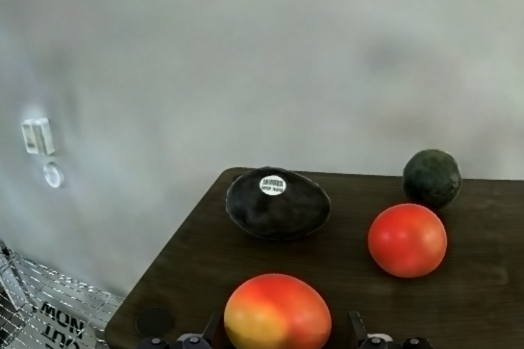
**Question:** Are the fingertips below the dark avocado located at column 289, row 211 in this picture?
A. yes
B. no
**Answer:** A

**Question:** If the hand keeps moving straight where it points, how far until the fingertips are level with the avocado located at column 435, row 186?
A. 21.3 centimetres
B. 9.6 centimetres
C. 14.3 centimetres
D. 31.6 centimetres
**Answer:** B

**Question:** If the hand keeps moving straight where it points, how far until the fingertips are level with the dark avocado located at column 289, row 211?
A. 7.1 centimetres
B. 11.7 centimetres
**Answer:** A

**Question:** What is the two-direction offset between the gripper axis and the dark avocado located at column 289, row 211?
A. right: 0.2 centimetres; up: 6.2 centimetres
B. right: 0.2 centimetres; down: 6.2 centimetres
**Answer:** A

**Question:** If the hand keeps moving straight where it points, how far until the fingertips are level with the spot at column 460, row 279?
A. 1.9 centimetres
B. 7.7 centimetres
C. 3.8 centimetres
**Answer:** C

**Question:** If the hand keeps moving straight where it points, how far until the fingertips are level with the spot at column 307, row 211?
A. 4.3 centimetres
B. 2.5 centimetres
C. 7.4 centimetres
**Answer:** C

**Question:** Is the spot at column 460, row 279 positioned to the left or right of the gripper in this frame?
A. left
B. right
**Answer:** B

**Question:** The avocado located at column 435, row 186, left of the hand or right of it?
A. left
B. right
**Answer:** B

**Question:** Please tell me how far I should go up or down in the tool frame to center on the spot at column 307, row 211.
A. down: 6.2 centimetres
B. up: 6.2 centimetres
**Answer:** B

